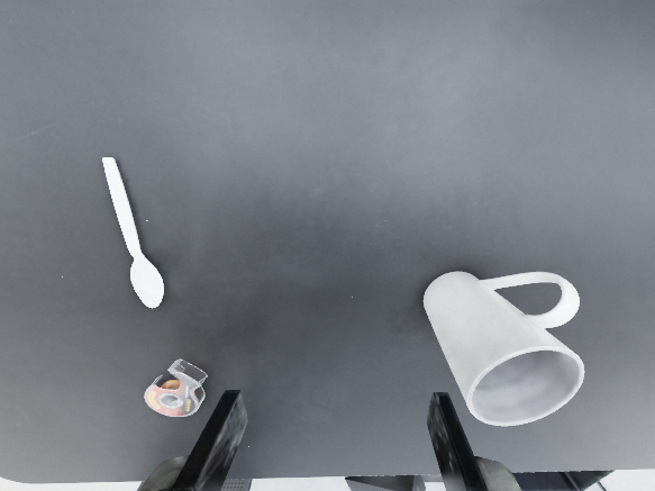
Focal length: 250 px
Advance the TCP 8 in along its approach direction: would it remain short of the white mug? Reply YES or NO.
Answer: NO.
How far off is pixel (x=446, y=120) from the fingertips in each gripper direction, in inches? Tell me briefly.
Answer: 3.6 in right, 5.3 in up and 6.2 in forward.
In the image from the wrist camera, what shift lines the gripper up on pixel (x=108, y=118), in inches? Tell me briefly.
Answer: It needs 7.5 in left and 5.3 in up.
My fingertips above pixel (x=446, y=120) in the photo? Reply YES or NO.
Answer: NO.
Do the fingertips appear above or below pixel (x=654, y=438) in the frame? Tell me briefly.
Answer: In the frame, the fingertips are above pixel (x=654, y=438).
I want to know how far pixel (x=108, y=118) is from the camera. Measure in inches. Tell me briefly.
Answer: 8.0 in from the camera.
